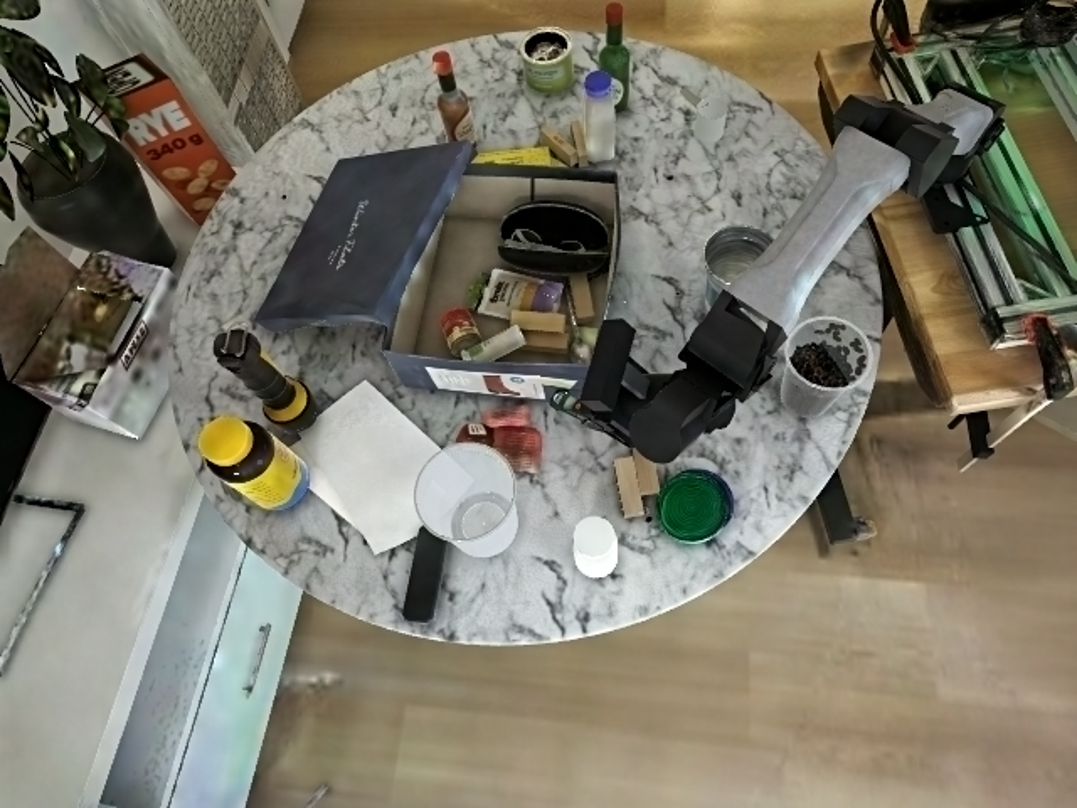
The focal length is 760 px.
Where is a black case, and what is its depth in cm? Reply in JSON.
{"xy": [564, 217], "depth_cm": 113.0}
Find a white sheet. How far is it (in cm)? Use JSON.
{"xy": [352, 460], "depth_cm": 101.8}
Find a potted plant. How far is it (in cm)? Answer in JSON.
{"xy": [78, 175], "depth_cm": 116.7}
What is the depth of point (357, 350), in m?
1.10
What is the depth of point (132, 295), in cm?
118.4
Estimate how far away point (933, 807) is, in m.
1.42
